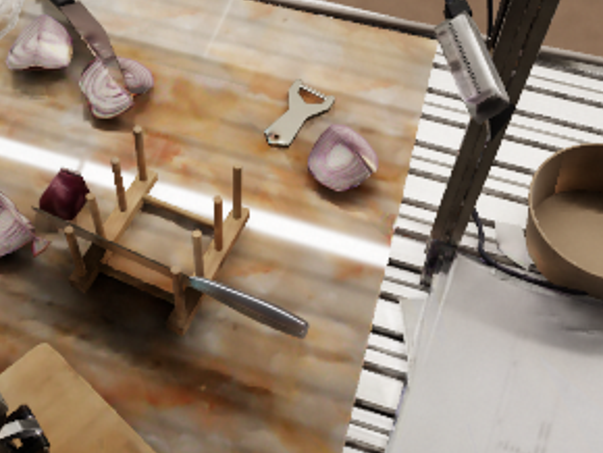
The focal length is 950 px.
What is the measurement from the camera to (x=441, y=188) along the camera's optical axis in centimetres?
105.6

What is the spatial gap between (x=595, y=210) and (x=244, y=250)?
0.38 metres

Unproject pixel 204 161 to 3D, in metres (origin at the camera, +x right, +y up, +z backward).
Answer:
(-0.109, 0.073, -1.054)

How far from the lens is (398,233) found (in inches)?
40.74

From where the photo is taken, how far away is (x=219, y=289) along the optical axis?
2.828ft

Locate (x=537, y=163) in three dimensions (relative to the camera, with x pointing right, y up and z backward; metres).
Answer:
(0.259, 0.071, -1.081)

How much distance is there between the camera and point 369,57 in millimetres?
1150

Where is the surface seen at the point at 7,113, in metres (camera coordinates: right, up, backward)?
(-0.342, 0.132, -1.074)

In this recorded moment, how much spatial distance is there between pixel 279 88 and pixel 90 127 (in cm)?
22.6

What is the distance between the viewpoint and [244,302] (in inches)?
33.61

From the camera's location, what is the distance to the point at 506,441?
89.2 cm

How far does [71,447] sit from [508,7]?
1.745 ft

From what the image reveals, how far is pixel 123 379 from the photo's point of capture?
91.1 centimetres

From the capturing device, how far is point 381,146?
108.0 cm

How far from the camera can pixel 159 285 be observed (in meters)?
0.97
